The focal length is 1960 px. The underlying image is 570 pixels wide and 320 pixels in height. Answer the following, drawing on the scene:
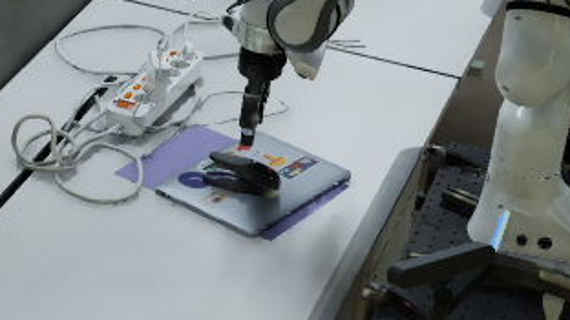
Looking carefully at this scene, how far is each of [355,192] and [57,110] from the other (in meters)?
0.574

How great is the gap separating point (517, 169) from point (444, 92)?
2.467 feet

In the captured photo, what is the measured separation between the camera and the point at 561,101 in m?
3.085

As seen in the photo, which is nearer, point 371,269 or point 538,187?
point 538,187

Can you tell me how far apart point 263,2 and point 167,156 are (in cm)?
43.6

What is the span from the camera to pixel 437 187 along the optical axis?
3.406m

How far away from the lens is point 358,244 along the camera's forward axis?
3.288 meters

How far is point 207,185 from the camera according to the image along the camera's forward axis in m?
3.360

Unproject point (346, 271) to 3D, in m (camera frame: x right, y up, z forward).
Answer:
(0.100, -0.182, 3.208)

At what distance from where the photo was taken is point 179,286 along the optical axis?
3.101 m

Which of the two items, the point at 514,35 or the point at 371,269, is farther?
the point at 371,269

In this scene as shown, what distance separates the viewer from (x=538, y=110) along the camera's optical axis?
308.0 cm

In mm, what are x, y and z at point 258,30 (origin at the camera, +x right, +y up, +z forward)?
(-43, 210, 3176)

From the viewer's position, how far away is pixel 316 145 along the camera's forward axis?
11.725ft

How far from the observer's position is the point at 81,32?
386.4 cm

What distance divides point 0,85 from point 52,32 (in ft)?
0.808

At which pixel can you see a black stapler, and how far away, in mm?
(258, 174), 3323 mm
